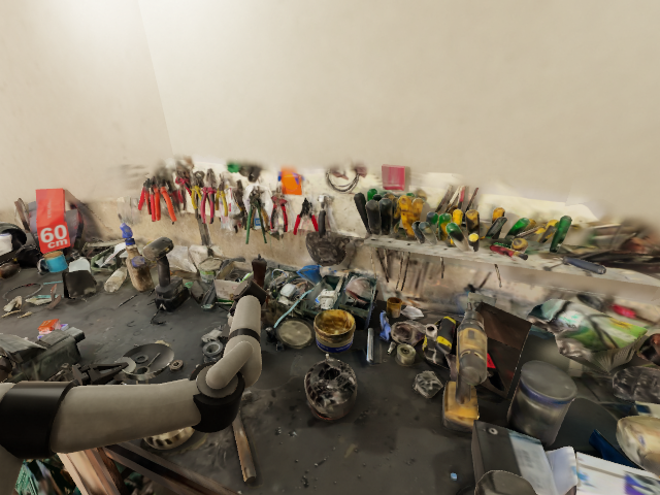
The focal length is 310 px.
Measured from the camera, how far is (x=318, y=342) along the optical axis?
93.3cm

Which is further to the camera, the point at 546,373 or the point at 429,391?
the point at 429,391

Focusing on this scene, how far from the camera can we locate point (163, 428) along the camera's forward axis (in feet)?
1.387

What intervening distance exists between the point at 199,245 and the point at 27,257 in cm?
79.0

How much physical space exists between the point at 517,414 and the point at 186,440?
28.59 inches

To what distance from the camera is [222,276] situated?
3.779 ft

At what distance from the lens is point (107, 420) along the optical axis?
38.6cm

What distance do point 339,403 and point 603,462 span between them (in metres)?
0.482

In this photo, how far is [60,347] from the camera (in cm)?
78.8

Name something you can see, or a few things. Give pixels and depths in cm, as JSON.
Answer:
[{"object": "dark green parts bin", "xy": [362, 308], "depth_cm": 102.2}, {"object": "dark flat panel", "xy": [501, 344], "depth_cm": 75.6}, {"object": "grey cylindrical container", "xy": [539, 415], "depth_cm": 66.9}, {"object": "beige container", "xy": [656, 449], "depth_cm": 59.3}]

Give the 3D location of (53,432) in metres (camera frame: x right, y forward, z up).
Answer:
(-0.335, 0.360, -0.224)

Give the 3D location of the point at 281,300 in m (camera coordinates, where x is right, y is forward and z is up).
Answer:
(-0.174, 1.081, -0.186)

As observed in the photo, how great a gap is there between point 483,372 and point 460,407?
143 millimetres

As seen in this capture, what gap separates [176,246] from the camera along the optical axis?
1283mm

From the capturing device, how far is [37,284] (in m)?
1.210

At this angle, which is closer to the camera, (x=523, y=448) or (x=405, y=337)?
(x=523, y=448)

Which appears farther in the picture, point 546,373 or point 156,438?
point 546,373

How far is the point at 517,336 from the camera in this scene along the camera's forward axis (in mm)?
859
